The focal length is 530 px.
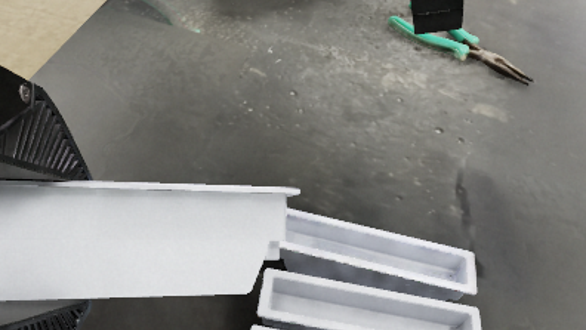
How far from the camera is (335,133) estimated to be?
1.598 ft

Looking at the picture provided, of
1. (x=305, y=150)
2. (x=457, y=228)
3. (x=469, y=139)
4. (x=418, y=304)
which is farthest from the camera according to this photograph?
(x=469, y=139)

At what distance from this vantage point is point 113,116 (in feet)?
1.50

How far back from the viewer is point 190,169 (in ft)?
1.41

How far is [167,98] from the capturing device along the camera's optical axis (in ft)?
1.59

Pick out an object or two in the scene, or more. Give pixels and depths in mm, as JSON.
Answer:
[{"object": "green handled pliers", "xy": [469, 45], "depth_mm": 612}, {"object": "housing", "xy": [102, 243], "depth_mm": 176}]

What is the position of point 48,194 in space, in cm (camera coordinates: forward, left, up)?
(17.2, 8.0, -1.0)

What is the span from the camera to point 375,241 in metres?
0.37

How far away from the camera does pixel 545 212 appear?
1.508ft

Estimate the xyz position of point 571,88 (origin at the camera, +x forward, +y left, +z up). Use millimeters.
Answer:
(599, -302, 83)

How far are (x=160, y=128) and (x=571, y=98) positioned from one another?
43.1cm

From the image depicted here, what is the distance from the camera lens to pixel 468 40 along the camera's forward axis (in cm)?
61.4

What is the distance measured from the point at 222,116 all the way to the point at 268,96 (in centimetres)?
5.3

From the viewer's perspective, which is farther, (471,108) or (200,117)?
(471,108)

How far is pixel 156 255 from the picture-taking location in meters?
0.18

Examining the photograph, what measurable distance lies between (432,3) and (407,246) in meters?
0.16

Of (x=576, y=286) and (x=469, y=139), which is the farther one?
(x=469, y=139)

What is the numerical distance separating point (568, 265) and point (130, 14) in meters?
0.48
